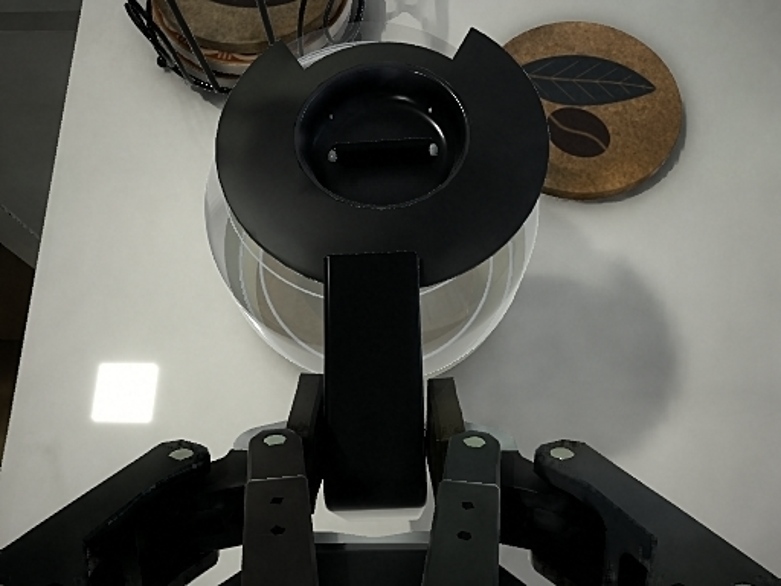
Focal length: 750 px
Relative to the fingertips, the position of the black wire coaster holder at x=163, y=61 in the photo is higher.
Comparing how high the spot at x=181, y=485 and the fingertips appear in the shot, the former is lower.
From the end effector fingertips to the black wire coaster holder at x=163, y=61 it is 251 millimetres.
